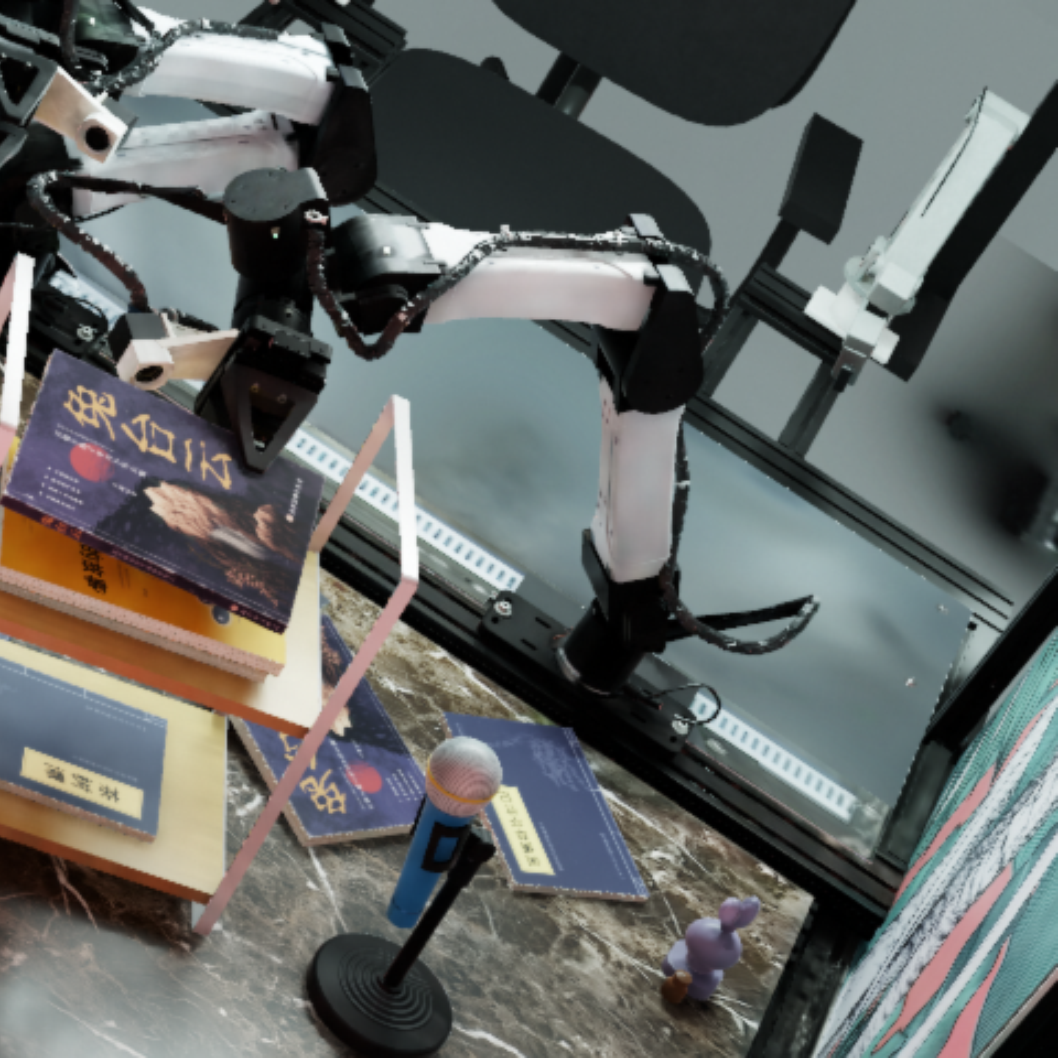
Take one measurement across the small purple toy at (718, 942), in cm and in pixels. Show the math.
Physical span ≈ 4.3 cm
Opposite edges: (694, 923), (738, 958)
Span in pixels = √((738 − 694)² + (958 − 923)²) = 56 px
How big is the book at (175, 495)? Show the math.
Physical span ≈ 21.1 cm
Opposite edges: (24, 425), (306, 556)
Span in pixels = √((306 − 24)² + (556 − 425)²) = 311 px
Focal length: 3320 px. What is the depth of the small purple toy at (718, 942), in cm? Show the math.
Distance from the camera = focal length × physical span ÷ span in pixels = 3320 × 4.3 ÷ 56 = 254.9 cm
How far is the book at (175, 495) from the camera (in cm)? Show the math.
Distance from the camera = focal length × physical span ÷ span in pixels = 3320 × 21.1 ÷ 311 = 225.2 cm
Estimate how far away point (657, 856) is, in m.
2.693
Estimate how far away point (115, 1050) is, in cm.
225.1
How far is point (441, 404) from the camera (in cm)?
305.0
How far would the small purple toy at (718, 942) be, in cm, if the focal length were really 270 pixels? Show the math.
Distance from the camera = focal length × physical span ÷ span in pixels = 270 × 4.3 ÷ 56 = 20.7 cm
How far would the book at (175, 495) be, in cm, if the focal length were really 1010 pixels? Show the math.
Distance from the camera = focal length × physical span ÷ span in pixels = 1010 × 21.1 ÷ 311 = 68.5 cm
